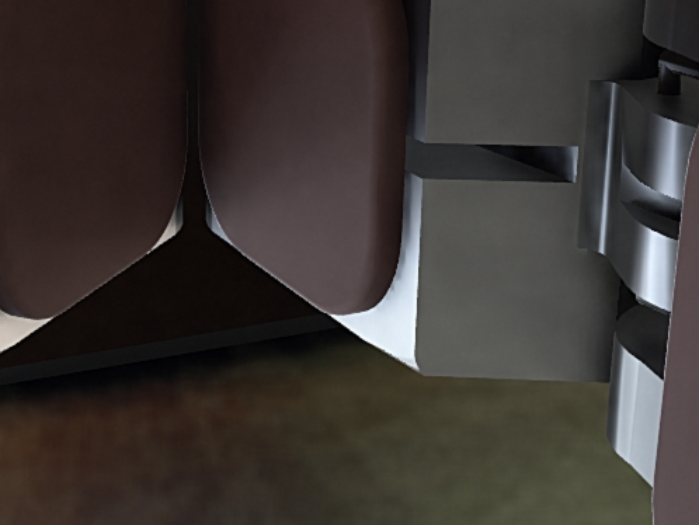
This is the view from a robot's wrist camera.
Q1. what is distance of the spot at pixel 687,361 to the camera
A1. The spot at pixel 687,361 sits about 3.1 inches away.

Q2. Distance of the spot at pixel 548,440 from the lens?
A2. I'd say 8.6 inches.

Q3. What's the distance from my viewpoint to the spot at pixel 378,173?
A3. Looks like 4.3 inches.

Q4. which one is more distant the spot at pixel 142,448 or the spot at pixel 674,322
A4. It would be the spot at pixel 142,448.

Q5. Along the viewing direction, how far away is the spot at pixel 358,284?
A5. About 4.5 inches from the camera.

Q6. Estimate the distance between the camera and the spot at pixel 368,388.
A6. Approximately 8.6 inches.

